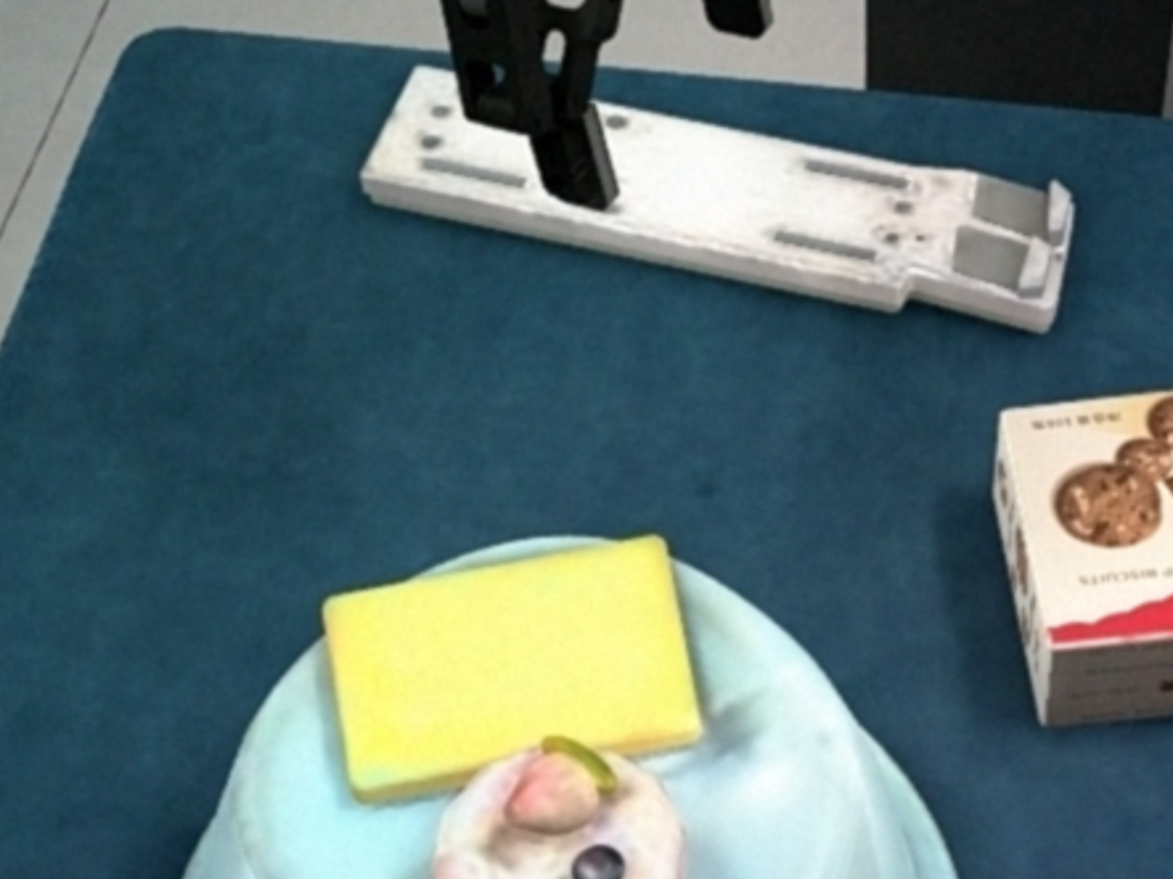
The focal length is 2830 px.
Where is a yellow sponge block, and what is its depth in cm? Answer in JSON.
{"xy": [432, 673], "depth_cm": 83.5}
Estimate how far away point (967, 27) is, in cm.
128.7
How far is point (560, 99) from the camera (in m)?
0.83
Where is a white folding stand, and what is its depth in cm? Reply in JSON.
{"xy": [975, 252], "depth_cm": 104.6}
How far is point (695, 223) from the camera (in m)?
1.06
